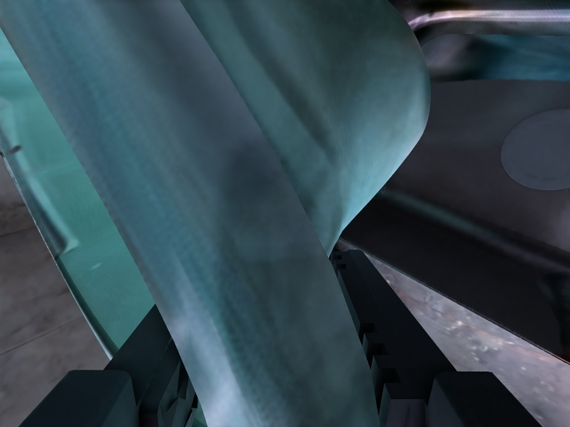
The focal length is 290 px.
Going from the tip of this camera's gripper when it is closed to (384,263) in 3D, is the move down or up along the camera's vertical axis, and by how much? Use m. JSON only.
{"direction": "down", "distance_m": 0.044}

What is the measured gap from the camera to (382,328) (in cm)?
4.1

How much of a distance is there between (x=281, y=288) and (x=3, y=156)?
1.312 ft

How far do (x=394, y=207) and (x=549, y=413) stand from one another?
0.268 meters

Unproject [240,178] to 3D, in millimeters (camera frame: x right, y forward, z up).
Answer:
(-3, 20, 2)

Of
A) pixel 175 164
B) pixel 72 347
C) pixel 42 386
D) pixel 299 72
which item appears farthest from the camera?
pixel 72 347

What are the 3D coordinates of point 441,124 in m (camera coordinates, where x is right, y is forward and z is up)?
(0.198, 0.360, 0.113)

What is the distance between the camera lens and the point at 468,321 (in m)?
0.291

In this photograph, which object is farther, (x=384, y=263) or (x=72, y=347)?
(x=72, y=347)

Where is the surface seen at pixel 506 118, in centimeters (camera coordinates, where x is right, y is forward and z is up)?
(24.3, 31.4, 10.5)

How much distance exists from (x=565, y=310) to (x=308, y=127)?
0.372 meters

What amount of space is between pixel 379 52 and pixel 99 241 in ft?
0.820

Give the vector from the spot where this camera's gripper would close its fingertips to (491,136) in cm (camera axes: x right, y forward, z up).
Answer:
(23.9, 26.1, 10.4)

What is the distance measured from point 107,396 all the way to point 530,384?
1.231ft

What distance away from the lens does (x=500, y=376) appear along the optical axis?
0.286 metres

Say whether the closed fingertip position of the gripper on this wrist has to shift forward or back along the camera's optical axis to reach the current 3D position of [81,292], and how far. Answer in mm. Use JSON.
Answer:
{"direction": "forward", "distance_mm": 127}

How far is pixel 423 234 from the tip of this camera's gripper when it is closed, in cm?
37.3

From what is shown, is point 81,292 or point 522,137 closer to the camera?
point 81,292

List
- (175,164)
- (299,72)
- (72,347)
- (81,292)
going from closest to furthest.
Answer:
(175,164), (299,72), (81,292), (72,347)

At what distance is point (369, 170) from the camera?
111 millimetres

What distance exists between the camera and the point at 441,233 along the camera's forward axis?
0.386 metres

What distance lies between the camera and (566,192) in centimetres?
29.8

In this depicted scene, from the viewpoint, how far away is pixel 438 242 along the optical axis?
1.230 feet

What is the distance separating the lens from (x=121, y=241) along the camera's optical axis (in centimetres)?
24.2

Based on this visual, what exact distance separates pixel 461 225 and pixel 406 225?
0.068 m

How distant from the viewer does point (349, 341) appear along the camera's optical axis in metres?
0.022
